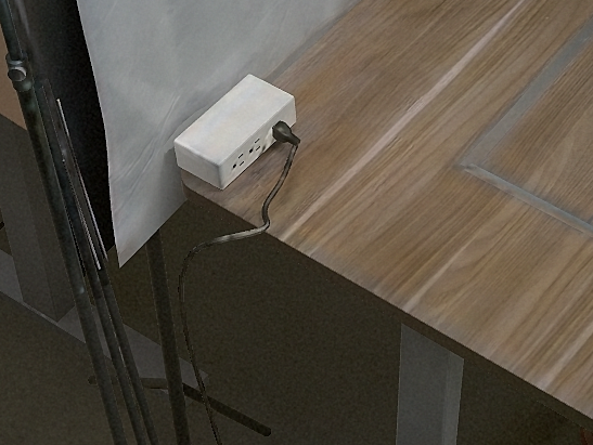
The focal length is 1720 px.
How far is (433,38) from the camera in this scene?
2.14 metres

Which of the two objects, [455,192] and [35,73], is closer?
[35,73]

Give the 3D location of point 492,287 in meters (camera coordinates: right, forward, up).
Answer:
(0.214, 1.873, -0.071)

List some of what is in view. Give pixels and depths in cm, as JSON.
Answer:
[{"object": "white power strip", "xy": [208, 155], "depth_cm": 195.5}]

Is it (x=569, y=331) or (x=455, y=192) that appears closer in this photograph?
(x=569, y=331)

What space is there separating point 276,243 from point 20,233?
3.156 feet

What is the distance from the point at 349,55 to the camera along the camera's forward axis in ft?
6.97

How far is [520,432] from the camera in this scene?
2.78m

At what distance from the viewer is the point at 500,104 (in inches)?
81.07

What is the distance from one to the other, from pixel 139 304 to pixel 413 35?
1013 mm

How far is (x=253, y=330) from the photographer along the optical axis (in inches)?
115.72

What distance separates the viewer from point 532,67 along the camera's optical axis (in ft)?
6.89

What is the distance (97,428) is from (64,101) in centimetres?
108.7

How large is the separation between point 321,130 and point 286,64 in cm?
13.7

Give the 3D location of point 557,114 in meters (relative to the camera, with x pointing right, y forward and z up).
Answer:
(0.311, 2.045, 0.129)

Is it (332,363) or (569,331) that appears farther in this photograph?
(332,363)

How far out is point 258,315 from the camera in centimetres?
296.1

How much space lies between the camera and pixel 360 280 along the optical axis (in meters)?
1.89
